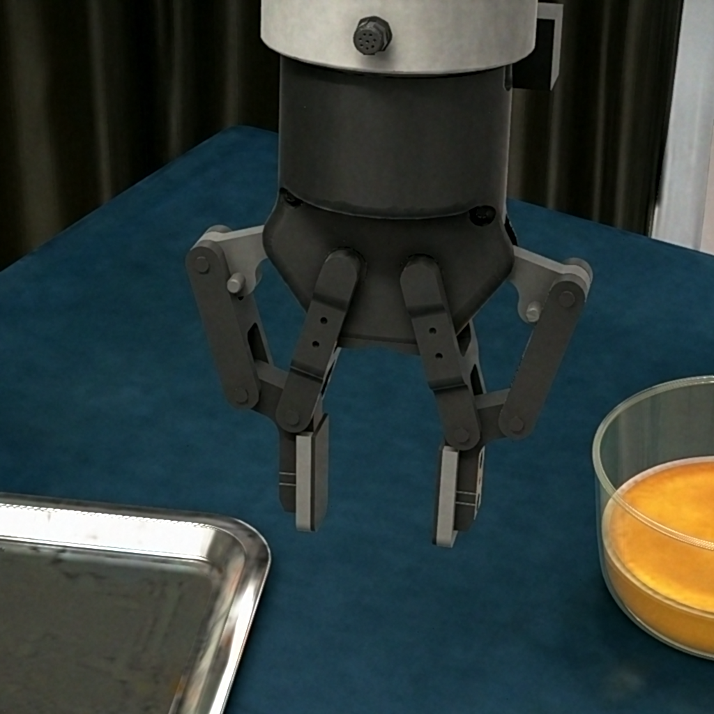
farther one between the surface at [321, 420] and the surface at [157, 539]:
surface at [157, 539]
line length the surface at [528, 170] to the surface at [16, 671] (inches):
26.6
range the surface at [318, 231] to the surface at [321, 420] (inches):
3.0
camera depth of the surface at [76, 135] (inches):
54.8
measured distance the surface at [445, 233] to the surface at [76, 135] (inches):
28.1
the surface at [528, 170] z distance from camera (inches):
58.6
